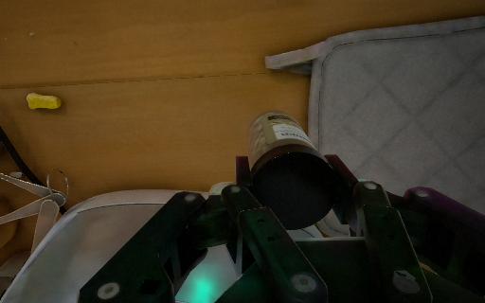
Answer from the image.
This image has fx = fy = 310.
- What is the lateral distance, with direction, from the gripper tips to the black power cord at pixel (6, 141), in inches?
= 9.2 left
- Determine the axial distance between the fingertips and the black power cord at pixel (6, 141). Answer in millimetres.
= 113
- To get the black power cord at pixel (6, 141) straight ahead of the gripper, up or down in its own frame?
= down
